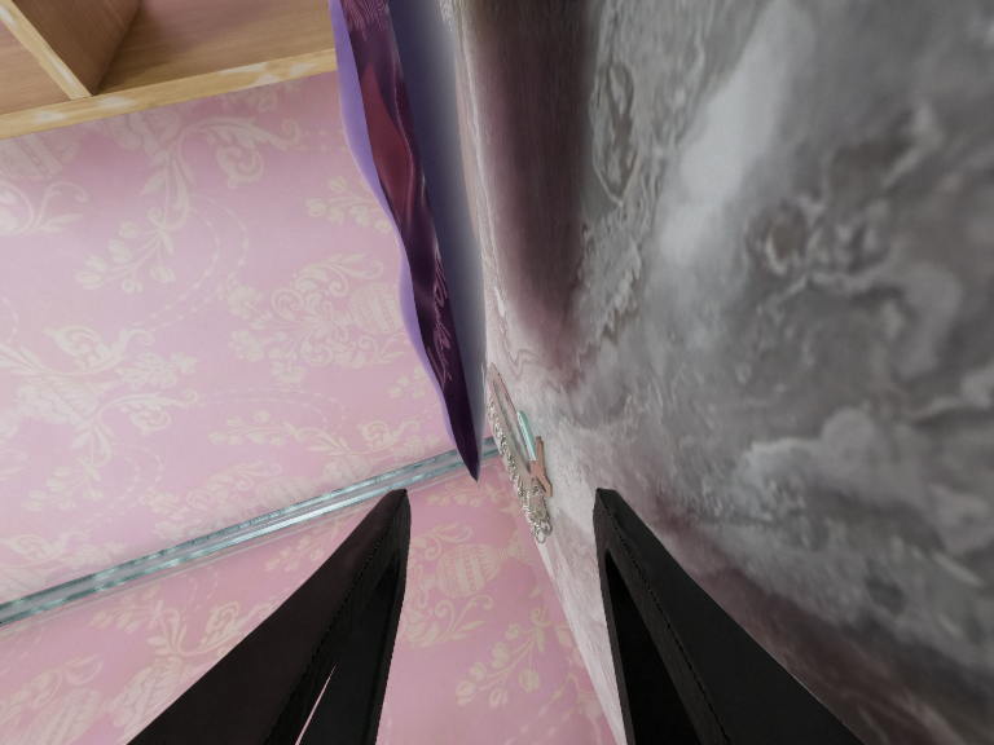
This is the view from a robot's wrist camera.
How far forward until the jaws are level with the brown keyring at x=535, y=484? Tell me briefly.
13.2 cm ahead.
how much to nudge the hand left or right for the brown keyring at x=535, y=484
Tell me briefly.
Probably 2.4 cm to the right.
Is my end effector aligned on the surface at x=562, y=225 inside 4.8 cm? Answer yes or no.
No.
If I wanted my jaws lined up with the surface at x=489, y=128, how far would I slide sideways? Tell me briefly.
Looks like 0.7 cm to the left.
distance left right from fingers to the surface at x=502, y=202? Tell me briefly.
Should be 0.2 cm to the left.
How much farther forward along the tool axis is the surface at x=502, y=202 than the fingertips? Tell me briefly.
The surface at x=502, y=202: 10.1 cm.
